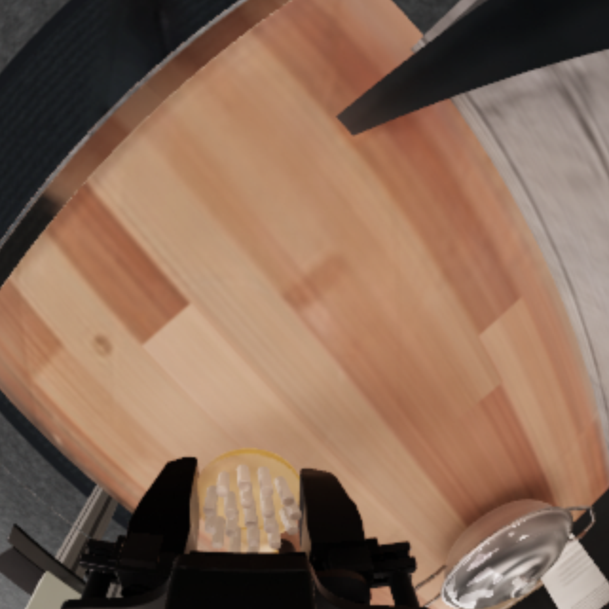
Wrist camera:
Can you tell me which is farther away, the yellow brush at pixel (234, 492) or the silver pot at pixel (477, 537)?
=> silver pot
Please tell me the depth of the surface at (528, 534) as seen from the camera. Give it in meters.
=> 0.164
0.25 m: is the surface at (183, 505) farther than that from the camera?
=> No.
Could you check if the surface at (562, 511) is closer to the camera than 0.3 m?
=> Yes.
Could you estimate how far the surface at (344, 501) is from the camera? Give it in meters.
=> 0.110
the surface at (92, 568) vs the surface at (207, 568), which is further away
=> surface at (92, 568)
how far away is the surface at (477, 602) from the camera in this shot
Give it in meters.
=> 0.175
